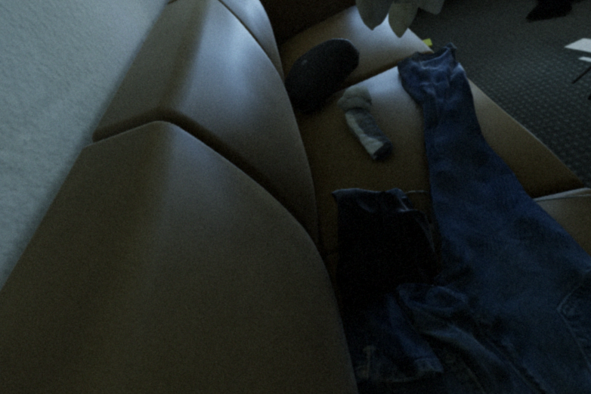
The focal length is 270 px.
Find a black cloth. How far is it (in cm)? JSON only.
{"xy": [400, 242], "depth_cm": 42.8}
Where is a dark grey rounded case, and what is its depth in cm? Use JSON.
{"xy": [311, 84], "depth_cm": 86.4}
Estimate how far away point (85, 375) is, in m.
0.15
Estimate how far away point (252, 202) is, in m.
0.34
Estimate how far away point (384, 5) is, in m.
0.64
